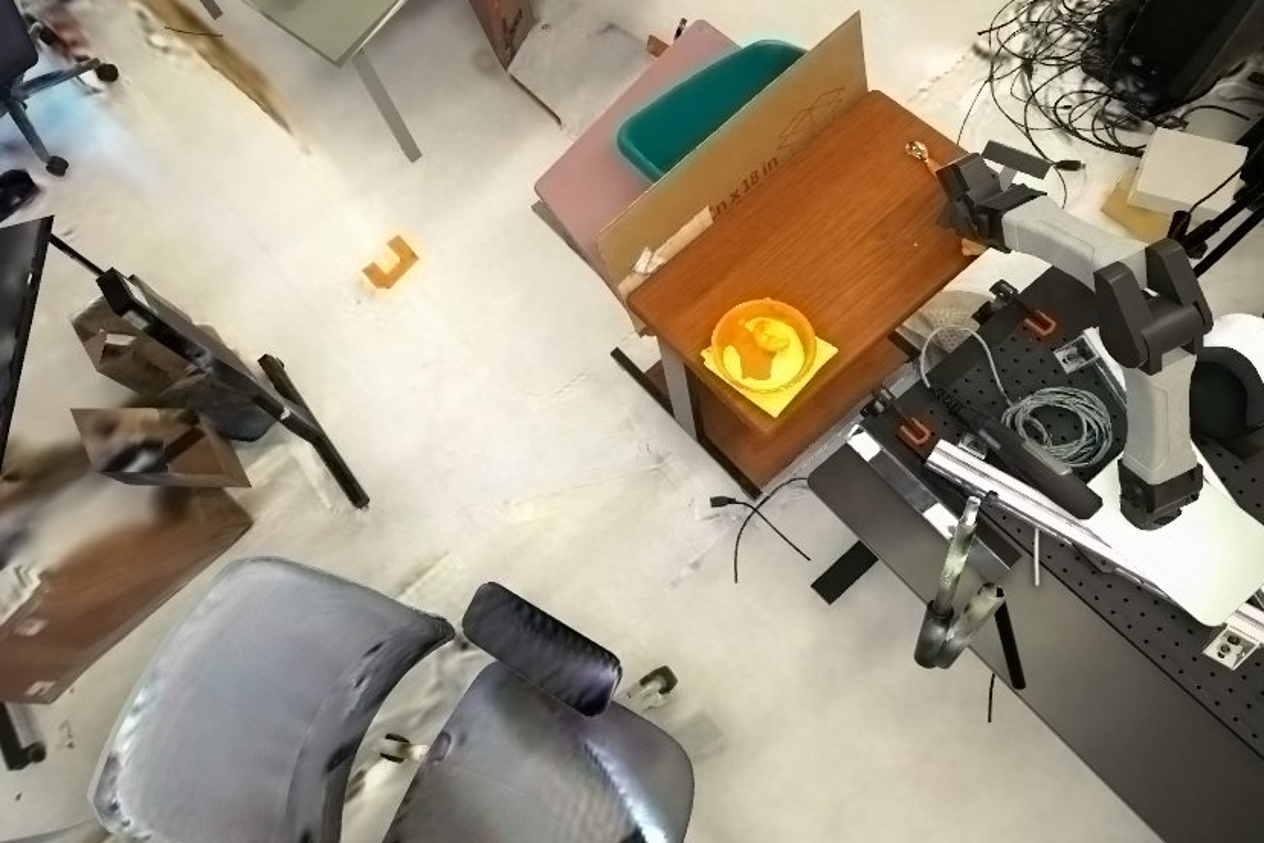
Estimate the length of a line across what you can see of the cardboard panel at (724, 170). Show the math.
Physical size ~ 60.6 cm
Edge pixels: (616, 288), (860, 24)
Size in pixels = sqrt((860 - 616)**2 + (288 - 24)**2) = 359 px
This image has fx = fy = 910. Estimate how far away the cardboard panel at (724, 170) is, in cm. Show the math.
Depth = focal length * physical size / size in pixels = 910 * 60.6 / 359 = 153.6 cm
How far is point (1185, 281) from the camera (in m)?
1.020
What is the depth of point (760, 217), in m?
1.593
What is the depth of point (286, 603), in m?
1.285
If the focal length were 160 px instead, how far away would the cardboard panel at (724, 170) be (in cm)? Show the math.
Depth = focal length * physical size / size in pixels = 160 * 60.6 / 359 = 27.0 cm
